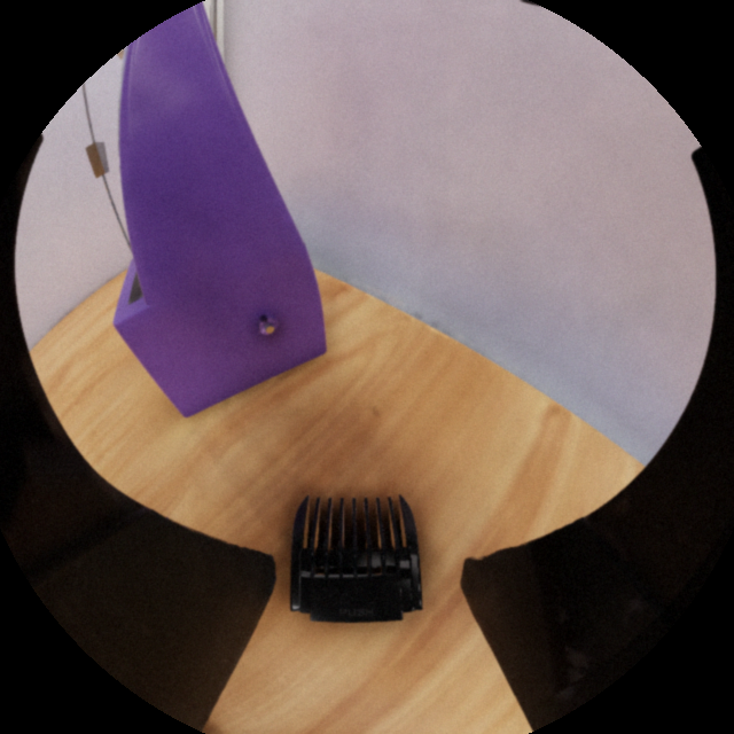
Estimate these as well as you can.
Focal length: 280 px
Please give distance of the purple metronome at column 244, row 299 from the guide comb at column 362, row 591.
Best guess: 126 millimeters.

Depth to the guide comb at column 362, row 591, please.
It's 75 millimeters away.

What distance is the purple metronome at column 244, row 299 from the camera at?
It's about 112 millimeters away.

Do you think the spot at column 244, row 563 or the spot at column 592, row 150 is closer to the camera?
The spot at column 244, row 563, I think.

